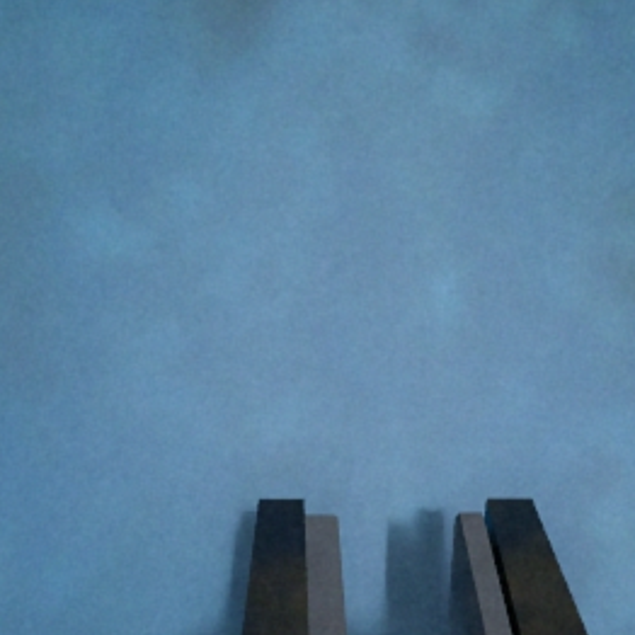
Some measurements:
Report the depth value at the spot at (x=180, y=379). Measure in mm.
Looks like 149 mm.
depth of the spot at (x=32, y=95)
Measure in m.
Close to 0.154 m.
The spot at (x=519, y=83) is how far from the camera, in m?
Roughly 0.155 m from the viewpoint.
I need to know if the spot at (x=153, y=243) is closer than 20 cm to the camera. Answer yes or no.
Yes.
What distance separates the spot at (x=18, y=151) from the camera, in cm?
Looks like 15.3 cm.
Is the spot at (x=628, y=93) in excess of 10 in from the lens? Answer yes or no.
No.
